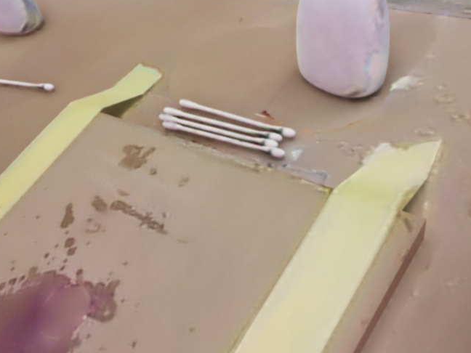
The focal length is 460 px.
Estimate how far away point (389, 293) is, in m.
0.155
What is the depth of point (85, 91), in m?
0.285
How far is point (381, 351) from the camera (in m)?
0.150
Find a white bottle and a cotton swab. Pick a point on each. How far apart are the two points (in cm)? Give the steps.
White bottle: at (355, 43), depth ≈ 20.2 cm
Cotton swab: at (183, 102), depth ≈ 24.9 cm
Offset in the image plane ≈ 8.2 cm
Depth offset = 24.9 - 20.2 = 4.7 cm
Straight-line distance = √(offset in the image plane² + depth offset²) = √(8.2² + 4.7²) = 9.5 cm
